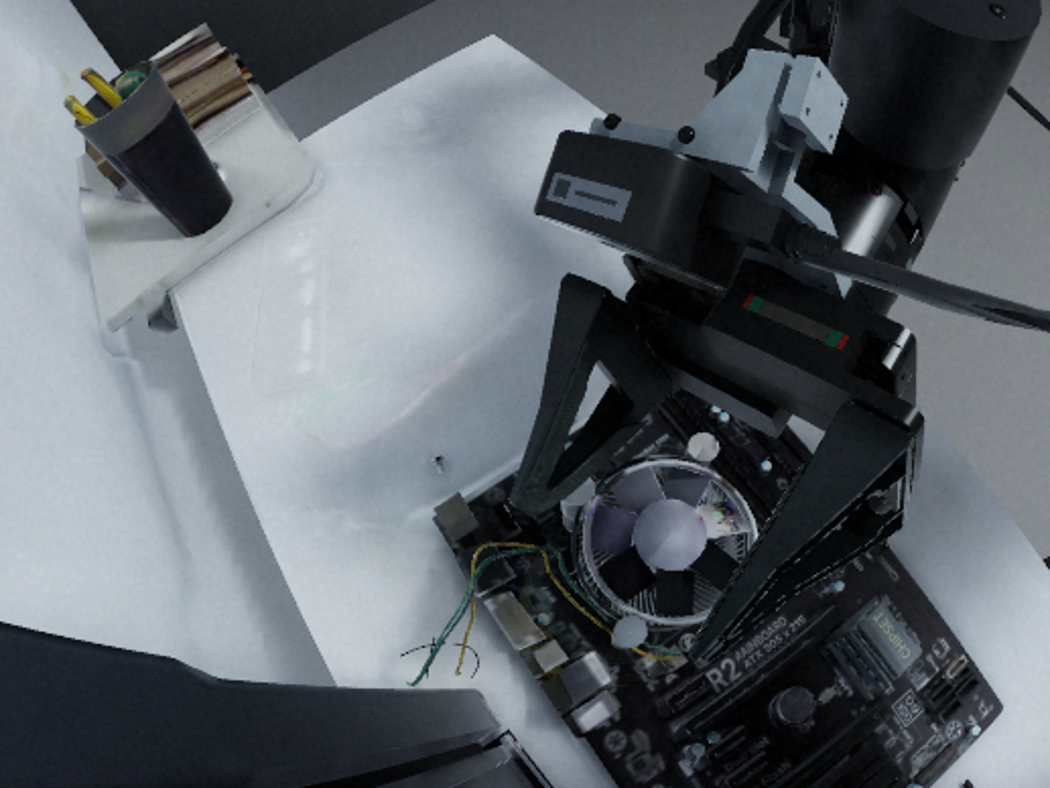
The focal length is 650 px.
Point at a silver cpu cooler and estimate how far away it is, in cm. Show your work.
Pixel: (652, 524)
Edges: (576, 575), (749, 507)
Size in the image = sqrt((749 - 576)^2 + (575 - 507)^2) = 186 px
True size: about 9.5 cm
Distance = focal length * true size / size in the image = 650 * 9.5 / 186 = 33.2 cm
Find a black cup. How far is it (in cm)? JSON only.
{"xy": [163, 155], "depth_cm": 47.0}
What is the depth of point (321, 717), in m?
0.158
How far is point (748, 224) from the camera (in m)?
0.123
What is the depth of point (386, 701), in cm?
20.9
